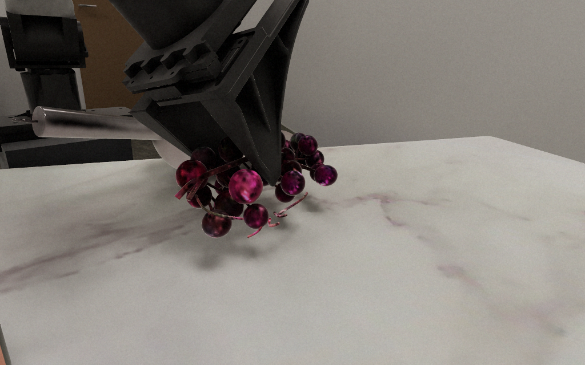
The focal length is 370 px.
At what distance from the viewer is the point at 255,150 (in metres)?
0.22

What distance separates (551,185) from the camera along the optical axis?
389 millimetres

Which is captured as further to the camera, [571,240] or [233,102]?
[571,240]

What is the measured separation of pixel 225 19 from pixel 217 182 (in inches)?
4.38

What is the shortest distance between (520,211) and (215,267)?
0.26 meters

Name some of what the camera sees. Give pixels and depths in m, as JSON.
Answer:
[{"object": "dark red grapes", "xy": [228, 202], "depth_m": 0.222}]

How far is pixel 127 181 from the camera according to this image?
13.84 inches

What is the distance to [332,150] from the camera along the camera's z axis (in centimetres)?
47.8

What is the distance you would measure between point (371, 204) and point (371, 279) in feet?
0.36

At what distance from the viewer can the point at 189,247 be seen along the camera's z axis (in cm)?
24.7

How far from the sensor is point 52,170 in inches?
14.58

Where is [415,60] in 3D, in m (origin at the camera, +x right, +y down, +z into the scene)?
(0.608, -0.608, 1.856)

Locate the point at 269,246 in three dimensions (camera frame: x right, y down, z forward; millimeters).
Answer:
(-16, 43, 252)

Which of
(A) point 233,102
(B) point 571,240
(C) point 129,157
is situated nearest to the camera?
(A) point 233,102

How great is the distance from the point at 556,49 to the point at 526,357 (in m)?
1.40

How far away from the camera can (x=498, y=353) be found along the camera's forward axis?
0.566ft

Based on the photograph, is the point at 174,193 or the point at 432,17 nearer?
the point at 174,193

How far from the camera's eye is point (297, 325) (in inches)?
7.25
